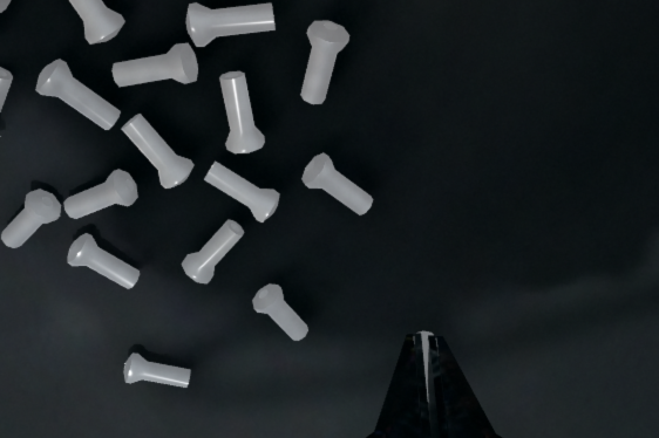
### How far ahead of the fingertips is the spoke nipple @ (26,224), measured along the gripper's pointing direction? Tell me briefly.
Approximately 0.8 centimetres.

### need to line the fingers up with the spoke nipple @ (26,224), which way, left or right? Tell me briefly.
Left, I think.

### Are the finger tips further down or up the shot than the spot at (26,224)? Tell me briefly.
The finger tips are further down in the shot.

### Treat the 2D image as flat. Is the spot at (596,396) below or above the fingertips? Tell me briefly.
In the 2D image, the spot at (596,396) is below the fingertips.

